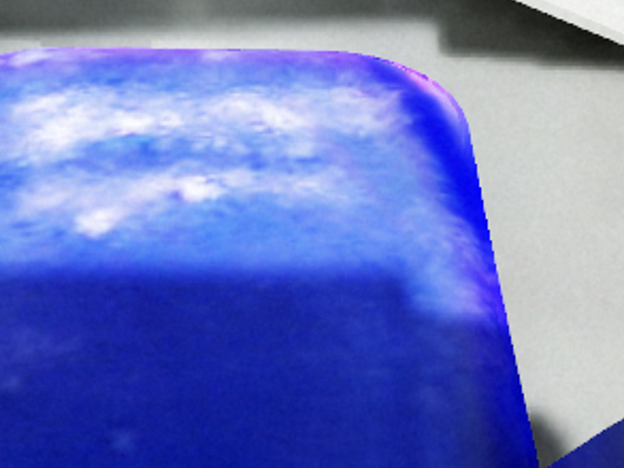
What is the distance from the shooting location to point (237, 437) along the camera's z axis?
0.079 meters

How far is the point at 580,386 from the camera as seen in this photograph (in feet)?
0.387

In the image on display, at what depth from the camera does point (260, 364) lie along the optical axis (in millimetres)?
84

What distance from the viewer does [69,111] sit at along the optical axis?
114mm

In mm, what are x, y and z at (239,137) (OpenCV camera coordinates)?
(-8, -10, 110)

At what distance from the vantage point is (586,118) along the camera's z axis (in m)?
0.155

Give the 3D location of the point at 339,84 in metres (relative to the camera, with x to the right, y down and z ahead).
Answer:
(0.003, -0.017, 0.118)

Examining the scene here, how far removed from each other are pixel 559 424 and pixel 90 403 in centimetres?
5.5

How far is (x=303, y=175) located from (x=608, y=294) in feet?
0.151

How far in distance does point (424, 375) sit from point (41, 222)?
40 millimetres

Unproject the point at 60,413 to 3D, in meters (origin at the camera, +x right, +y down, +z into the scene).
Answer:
(-0.019, 0.014, 0.081)

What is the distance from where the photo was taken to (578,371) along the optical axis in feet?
0.393

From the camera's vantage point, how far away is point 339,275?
0.093 meters

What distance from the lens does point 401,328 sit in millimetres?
88

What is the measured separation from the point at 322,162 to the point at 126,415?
37 millimetres

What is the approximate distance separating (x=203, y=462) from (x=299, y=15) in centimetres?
11.4

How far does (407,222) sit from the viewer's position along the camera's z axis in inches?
3.84
